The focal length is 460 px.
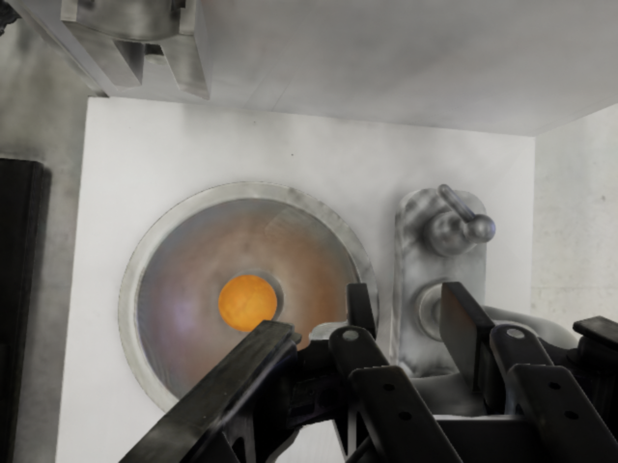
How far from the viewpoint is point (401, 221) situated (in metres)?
0.300

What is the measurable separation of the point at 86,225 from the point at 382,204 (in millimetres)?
189

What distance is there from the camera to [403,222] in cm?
29.6

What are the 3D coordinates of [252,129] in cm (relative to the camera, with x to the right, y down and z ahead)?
(-3.7, -6.7, 30.2)

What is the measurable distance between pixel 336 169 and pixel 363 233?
0.153 ft

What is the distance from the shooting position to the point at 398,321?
0.294 metres

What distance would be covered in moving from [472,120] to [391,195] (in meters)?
0.070

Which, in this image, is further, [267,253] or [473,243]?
[267,253]

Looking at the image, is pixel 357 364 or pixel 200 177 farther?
pixel 200 177

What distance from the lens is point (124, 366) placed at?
11.18 inches

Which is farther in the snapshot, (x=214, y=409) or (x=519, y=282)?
(x=519, y=282)

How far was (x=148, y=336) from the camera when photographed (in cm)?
29.6

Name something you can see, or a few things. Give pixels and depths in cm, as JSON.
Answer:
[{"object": "orange sphere", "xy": [255, 295], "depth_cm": 32.0}, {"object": "faucet handle", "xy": [441, 241], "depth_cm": 27.6}, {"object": "panel", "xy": [25, 14], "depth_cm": 19.5}]

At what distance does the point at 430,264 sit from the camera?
0.973 ft

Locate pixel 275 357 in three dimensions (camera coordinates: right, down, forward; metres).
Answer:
(-0.008, 0.031, 0.112)

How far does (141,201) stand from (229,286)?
3.31 inches

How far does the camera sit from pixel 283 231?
339mm

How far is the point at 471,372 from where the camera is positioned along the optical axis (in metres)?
0.138
